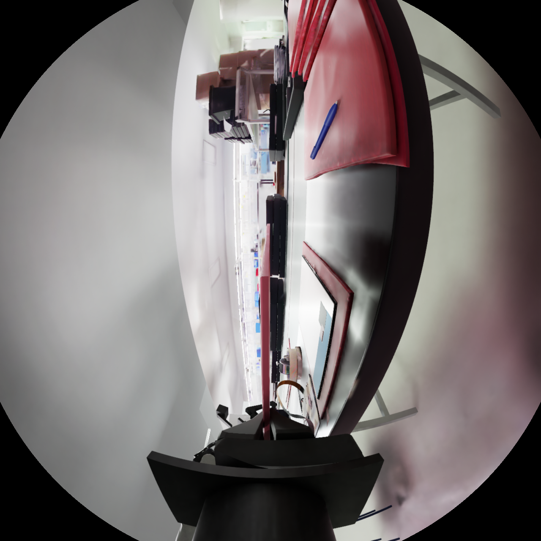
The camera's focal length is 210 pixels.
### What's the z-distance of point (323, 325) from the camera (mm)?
248 millimeters.

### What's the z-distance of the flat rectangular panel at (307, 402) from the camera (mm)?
323 millimeters.

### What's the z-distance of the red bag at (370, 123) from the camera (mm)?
101 millimeters.

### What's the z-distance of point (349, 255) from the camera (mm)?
189 millimeters.

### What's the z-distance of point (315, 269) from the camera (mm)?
328 millimeters.

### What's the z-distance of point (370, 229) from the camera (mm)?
143 millimeters.

